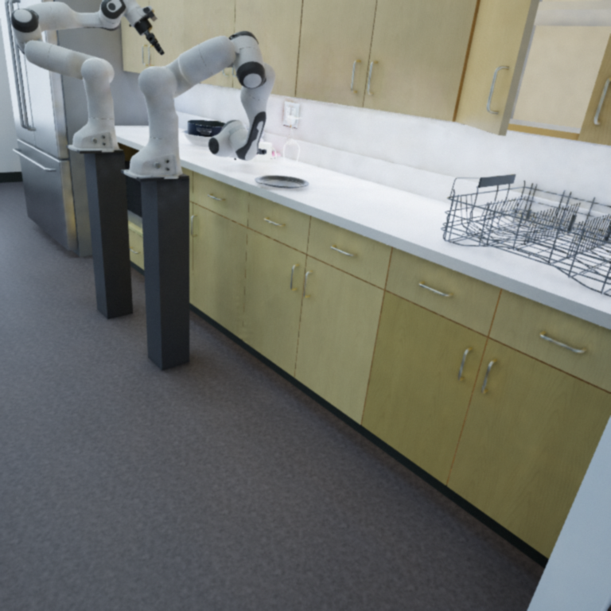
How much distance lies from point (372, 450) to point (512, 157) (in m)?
1.20

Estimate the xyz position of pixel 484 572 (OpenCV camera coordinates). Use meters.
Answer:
(0.530, 0.788, 1.484)

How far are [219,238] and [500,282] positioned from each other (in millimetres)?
1376

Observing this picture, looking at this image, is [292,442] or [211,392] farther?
[211,392]

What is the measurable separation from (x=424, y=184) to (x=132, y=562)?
1711mm

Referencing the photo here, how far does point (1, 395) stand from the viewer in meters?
2.02

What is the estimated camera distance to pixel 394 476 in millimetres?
1808

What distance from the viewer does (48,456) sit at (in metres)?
1.74

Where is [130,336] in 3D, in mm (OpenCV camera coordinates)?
(-885, 155, 2536)

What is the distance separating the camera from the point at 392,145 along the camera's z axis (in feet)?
7.17

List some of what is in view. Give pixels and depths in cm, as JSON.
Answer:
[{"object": "dish rack", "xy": [484, 182], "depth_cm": 156.3}, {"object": "door", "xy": [328, 340], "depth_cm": 189.6}]

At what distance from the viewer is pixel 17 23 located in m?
2.10

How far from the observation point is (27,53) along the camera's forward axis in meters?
2.16

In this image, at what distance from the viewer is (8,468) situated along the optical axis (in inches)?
65.74

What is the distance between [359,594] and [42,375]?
1.58 m

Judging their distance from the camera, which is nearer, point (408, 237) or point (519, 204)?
point (408, 237)

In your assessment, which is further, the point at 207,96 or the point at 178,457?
the point at 207,96

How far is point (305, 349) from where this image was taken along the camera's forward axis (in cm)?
201.7
